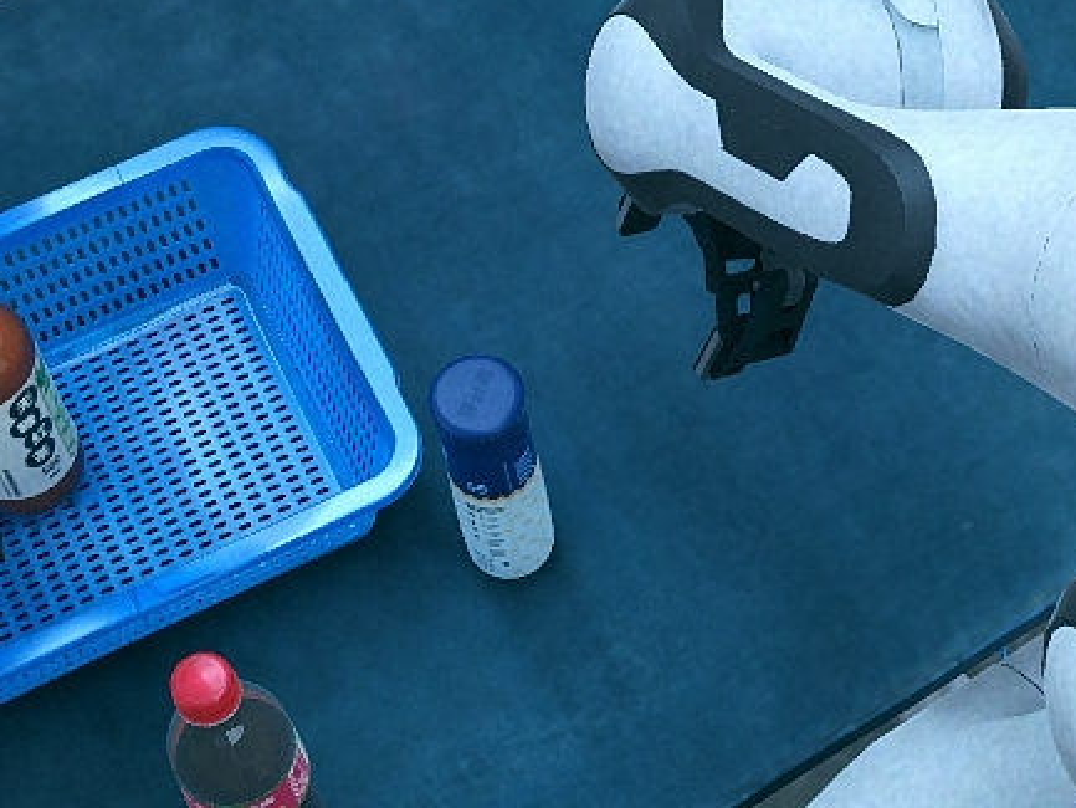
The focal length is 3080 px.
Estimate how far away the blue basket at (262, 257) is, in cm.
176.2
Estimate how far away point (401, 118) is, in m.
1.901
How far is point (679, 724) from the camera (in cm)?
169.4
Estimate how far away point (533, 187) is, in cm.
187.3
